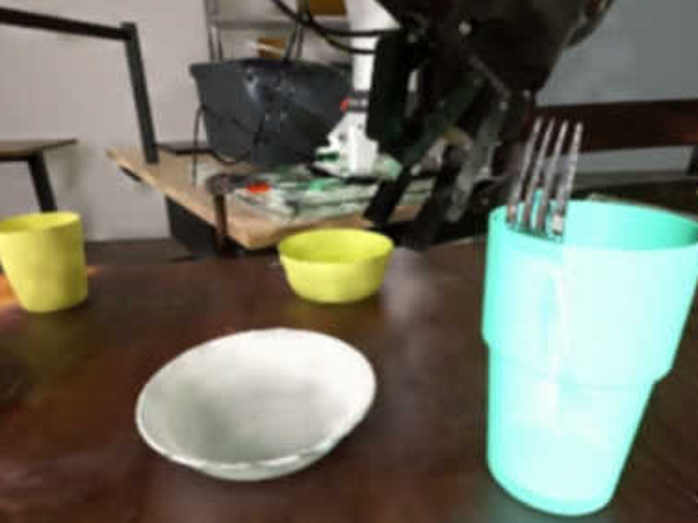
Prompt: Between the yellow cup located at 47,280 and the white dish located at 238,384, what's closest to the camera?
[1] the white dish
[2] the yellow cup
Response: [1] the white dish

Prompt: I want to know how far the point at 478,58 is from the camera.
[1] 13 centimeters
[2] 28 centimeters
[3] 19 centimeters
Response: [2] 28 centimeters

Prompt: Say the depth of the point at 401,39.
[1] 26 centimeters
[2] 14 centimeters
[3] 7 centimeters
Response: [1] 26 centimeters

